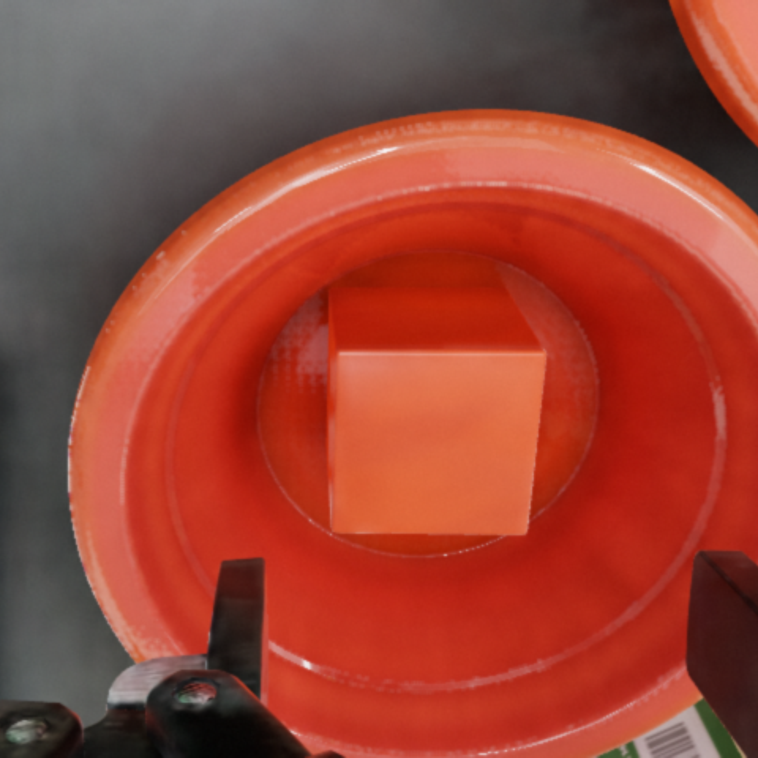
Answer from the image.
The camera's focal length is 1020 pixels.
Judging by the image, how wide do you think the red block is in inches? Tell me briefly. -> roughly 1.9 in
